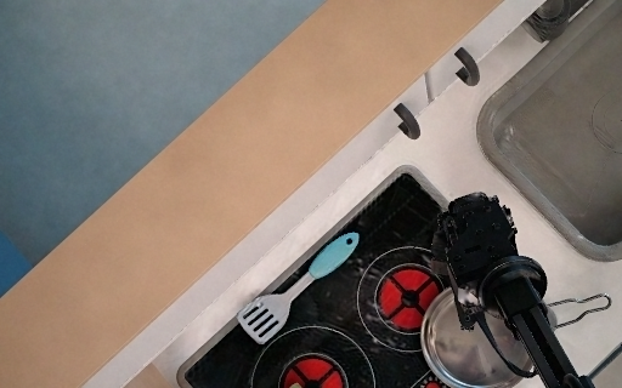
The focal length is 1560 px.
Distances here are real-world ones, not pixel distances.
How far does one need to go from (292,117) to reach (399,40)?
7.9 centimetres

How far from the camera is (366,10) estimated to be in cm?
94.8

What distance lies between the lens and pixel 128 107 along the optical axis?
210.7 cm

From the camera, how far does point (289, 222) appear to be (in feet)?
3.43

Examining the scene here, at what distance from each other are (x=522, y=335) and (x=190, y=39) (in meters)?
1.18

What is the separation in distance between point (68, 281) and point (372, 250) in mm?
460

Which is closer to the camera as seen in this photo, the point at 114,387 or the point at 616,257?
the point at 114,387

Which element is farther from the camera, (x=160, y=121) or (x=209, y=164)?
(x=160, y=121)

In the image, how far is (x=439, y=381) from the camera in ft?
4.38

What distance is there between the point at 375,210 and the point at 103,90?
0.84 metres

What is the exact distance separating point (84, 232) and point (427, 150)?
48.9cm

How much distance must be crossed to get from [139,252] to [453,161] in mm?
486

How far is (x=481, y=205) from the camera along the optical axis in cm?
112.9

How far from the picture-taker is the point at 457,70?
1.05 metres

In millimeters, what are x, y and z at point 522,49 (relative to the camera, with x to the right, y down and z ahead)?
(186, -127, 1373)

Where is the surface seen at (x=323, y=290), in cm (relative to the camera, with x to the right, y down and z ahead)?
(1.1, 8.4, 135.6)

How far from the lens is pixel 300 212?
1047 mm

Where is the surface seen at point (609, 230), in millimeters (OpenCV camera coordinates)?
(269, 33, 1410)

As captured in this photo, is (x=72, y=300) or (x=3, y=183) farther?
(x=3, y=183)

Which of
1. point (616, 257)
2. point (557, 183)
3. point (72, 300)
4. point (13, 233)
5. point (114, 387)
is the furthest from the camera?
point (13, 233)

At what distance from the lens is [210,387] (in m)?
1.35

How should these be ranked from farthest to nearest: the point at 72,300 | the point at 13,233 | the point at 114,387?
the point at 13,233 → the point at 114,387 → the point at 72,300

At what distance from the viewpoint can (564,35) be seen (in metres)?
1.37
